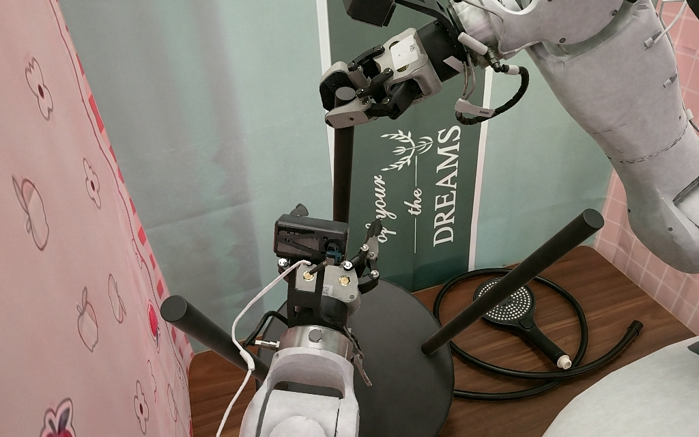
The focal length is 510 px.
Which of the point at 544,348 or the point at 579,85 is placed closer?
the point at 579,85

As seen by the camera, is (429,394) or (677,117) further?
(429,394)

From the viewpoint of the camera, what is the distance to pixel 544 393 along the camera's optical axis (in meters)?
0.934

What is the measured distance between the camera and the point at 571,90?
48.3cm

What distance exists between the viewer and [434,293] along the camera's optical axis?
1157 mm

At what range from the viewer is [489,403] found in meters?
0.923

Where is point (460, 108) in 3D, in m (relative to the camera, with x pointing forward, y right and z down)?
(0.479, 0.104, -0.103)

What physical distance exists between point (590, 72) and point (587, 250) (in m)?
0.890

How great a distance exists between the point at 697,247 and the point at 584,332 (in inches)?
21.54

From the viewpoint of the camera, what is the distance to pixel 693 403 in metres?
0.250

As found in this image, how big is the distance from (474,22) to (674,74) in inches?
7.73

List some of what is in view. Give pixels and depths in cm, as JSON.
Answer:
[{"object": "black shower hose", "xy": [557, 376], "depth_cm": 93.2}]

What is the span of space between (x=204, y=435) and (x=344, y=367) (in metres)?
0.543

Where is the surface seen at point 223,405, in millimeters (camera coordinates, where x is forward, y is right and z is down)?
(947, -234, 349)

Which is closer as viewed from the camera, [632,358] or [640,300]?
[632,358]

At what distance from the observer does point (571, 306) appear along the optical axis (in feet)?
3.624

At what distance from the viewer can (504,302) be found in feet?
3.565

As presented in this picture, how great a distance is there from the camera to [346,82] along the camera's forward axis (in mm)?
533
